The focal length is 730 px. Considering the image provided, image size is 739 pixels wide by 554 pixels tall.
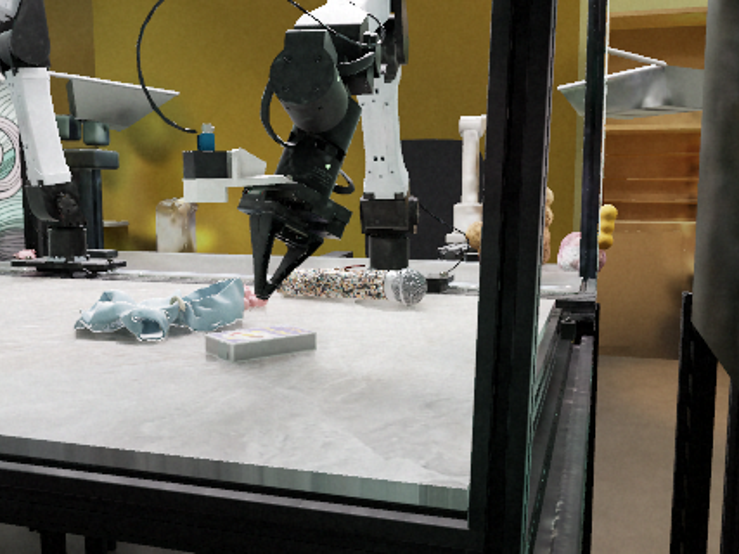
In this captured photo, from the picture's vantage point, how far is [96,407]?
51.4 centimetres

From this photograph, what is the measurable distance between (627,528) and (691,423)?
83.2 cm

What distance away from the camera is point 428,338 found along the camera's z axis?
75.3 centimetres

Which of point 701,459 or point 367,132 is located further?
point 701,459

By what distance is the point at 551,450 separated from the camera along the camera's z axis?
598 mm

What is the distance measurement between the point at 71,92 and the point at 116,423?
147.8 centimetres

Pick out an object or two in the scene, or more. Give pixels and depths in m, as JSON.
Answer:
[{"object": "small patterned flat box", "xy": [263, 338], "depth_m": 0.662}, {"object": "speckled cylinder", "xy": [412, 289], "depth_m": 0.945}, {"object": "light blue hooded jacket", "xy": [196, 307], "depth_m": 0.797}]

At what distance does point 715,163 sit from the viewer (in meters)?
1.037

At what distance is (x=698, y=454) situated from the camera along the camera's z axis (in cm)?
127.8

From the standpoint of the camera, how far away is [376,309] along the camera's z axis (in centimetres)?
94.6

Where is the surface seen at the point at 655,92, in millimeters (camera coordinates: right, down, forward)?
(577, -373, 1446)

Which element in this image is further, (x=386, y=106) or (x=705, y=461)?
(x=705, y=461)

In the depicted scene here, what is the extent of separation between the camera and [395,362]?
645mm

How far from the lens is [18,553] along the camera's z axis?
187.4 centimetres

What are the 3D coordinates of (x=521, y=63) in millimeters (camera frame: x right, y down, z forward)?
(68, -96, 324)

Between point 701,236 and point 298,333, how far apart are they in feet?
2.533

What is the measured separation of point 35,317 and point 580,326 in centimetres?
89.0
